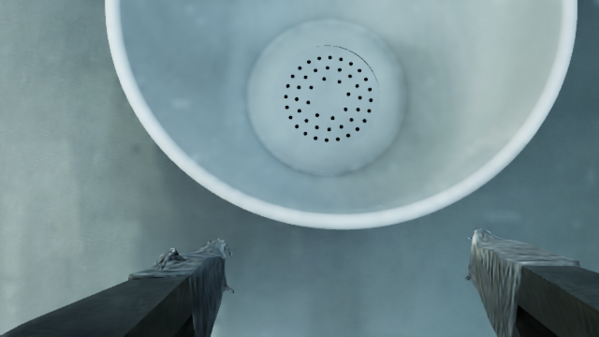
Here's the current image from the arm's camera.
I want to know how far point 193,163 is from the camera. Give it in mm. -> 142 millimeters
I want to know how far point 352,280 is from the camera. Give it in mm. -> 247 millimeters
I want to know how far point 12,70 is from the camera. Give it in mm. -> 263 millimeters
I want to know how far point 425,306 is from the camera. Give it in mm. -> 244 millimeters
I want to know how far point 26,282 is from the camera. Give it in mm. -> 249 millimeters
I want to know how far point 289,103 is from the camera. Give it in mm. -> 252 millimeters
